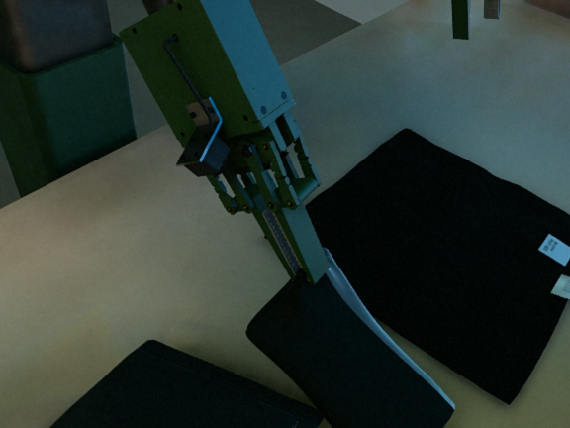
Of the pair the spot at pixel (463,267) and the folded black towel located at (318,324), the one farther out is the spot at pixel (463,267).
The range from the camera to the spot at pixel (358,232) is 0.68 m.
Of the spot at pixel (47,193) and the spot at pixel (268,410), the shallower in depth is the spot at pixel (268,410).
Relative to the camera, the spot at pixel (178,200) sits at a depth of 0.71 m.
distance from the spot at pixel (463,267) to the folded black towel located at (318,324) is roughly 0.26 m
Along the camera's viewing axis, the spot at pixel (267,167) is 0.41 m out.
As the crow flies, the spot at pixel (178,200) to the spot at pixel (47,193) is 0.16 m.
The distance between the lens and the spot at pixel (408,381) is 0.46 m.
